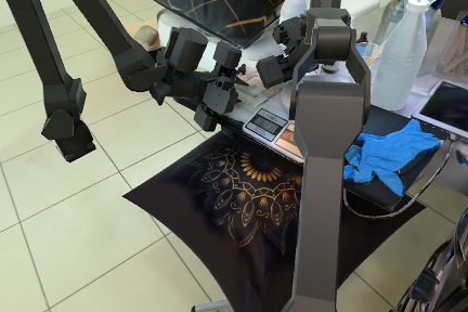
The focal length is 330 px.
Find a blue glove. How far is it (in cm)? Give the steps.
Location: (413, 146)
Edges: (365, 137), (407, 169)
Apparent size = √((407 - 365)² + (169 - 137)²) = 53 px
True size ≈ 9.5 cm
Depth = focal length · true size / apparent size = 330 · 9.5 / 53 = 59.2 cm
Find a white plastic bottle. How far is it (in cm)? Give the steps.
Location: (405, 41)
Edges: (381, 52), (420, 66)
Apparent size = √((420 - 381)² + (66 - 52)²) = 41 px
True size ≈ 8.1 cm
Depth = focal length · true size / apparent size = 330 · 8.1 / 41 = 65.2 cm
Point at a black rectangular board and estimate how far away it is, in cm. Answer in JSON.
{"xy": [380, 197], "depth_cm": 55.4}
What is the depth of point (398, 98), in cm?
70.6
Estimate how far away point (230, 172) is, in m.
0.704
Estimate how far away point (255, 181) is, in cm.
67.6
